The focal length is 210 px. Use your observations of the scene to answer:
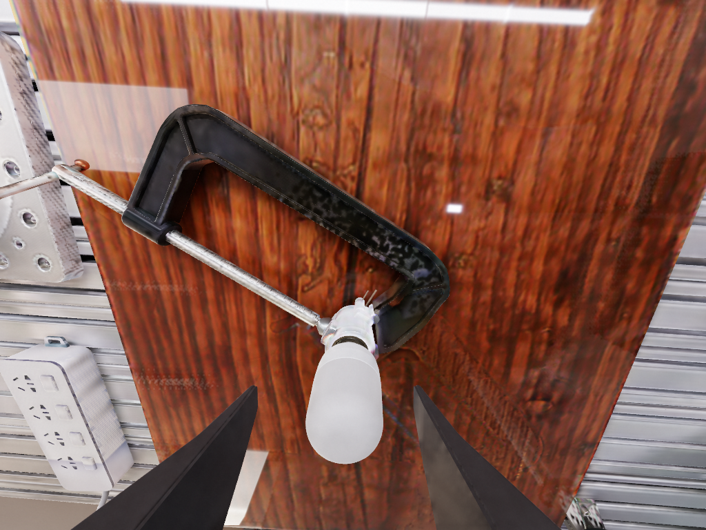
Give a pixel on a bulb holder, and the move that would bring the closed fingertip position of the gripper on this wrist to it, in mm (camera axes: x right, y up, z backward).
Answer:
(343, 324), offset (0, 10, -86)

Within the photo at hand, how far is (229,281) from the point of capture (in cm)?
22.9

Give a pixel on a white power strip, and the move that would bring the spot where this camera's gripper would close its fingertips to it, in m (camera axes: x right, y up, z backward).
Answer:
[56, 400], offset (-0.339, -0.096, -0.146)

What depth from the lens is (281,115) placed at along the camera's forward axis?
18.6cm

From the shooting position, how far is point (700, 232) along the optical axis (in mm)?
202

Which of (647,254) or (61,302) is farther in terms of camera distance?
(61,302)

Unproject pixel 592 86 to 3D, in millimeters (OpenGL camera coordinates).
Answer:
(200, 149, -174)

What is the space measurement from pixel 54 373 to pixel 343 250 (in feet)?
1.158

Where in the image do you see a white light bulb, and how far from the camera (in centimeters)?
(349,366), 13.3 centimeters

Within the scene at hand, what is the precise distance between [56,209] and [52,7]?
16.7 cm

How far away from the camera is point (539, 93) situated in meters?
0.176

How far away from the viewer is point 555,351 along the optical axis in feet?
0.786

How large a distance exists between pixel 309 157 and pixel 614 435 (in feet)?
1.646

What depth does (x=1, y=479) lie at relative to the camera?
32.9 cm

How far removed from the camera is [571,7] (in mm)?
161

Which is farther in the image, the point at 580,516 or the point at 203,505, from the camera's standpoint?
the point at 580,516

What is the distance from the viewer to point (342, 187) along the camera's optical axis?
0.657ft

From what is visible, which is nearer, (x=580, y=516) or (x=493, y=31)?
(x=493, y=31)

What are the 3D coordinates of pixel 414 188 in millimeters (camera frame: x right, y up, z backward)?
(58, 73, -199)

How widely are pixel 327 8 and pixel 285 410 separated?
0.415 m
